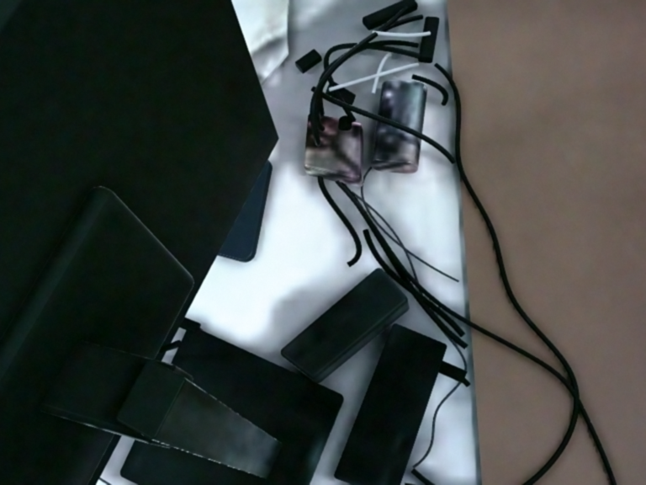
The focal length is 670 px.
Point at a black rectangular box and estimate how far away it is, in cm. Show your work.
Pixel: (387, 418)
Opposite edges: (363, 400), (421, 422)
Span in the image = sqrt((421 - 363)^2 + (422 - 400)^2) = 62 px
Real span ≈ 5.6 cm
Depth = focal length * real span / span in the image = 670 * 5.6 / 62 = 60.5 cm
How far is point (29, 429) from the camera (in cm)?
38.6
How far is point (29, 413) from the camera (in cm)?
38.0
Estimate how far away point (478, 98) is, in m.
0.742
